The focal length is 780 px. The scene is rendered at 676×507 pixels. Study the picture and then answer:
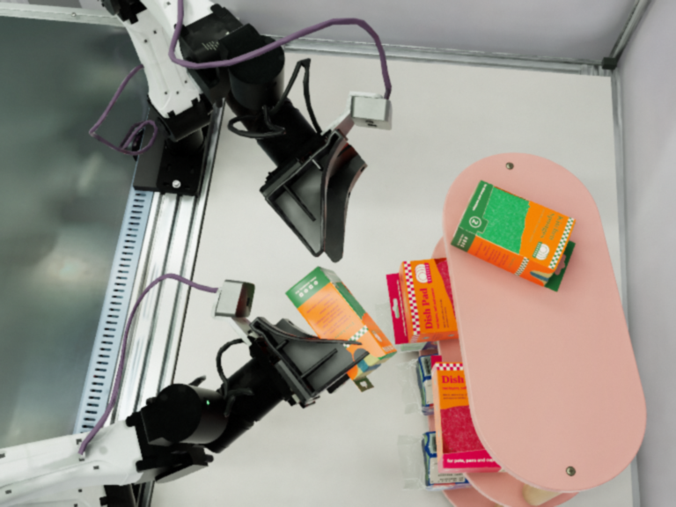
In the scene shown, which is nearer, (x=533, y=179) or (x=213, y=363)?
(x=533, y=179)

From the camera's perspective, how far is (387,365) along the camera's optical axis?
1224mm

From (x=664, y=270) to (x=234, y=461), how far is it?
692mm

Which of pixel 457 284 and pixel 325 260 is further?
pixel 325 260

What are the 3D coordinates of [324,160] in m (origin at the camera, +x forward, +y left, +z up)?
(0.792, 0.014, 0.094)

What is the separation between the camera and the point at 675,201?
1.135 m

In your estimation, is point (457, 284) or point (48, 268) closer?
point (457, 284)

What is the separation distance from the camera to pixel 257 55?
74.9cm

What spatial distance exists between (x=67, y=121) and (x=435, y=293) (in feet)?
2.546

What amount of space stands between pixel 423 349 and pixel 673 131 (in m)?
0.497

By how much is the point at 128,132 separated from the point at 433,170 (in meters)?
0.534

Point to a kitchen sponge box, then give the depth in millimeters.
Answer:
(329,310), 806 millimeters

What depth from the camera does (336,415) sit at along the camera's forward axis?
3.911ft

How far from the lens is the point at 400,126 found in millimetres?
1404

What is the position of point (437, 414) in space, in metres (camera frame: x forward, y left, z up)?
(0.974, -0.124, -0.200)

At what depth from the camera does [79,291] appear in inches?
50.04

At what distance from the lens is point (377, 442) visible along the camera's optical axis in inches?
46.28

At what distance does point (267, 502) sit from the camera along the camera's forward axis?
114.1cm
